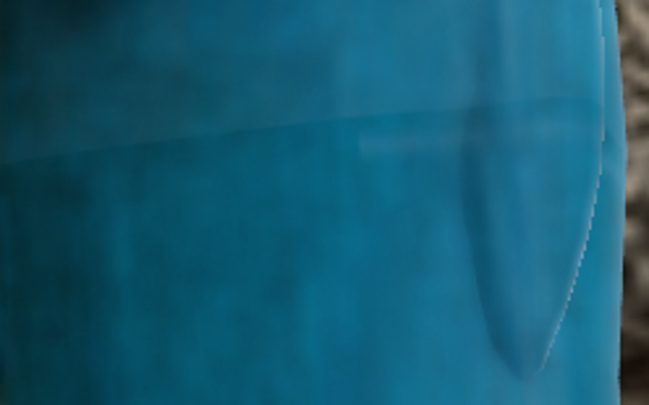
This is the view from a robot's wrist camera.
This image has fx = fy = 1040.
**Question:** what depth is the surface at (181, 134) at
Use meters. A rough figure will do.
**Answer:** ~0.08 m.

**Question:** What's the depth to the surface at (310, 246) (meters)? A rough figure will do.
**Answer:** ~0.08 m.

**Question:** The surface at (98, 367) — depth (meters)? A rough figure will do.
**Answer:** ~0.08 m.

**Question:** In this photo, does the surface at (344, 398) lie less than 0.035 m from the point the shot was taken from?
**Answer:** No.

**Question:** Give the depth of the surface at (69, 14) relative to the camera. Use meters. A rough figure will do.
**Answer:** ~0.08 m.

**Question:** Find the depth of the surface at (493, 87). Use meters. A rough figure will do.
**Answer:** ~0.07 m.

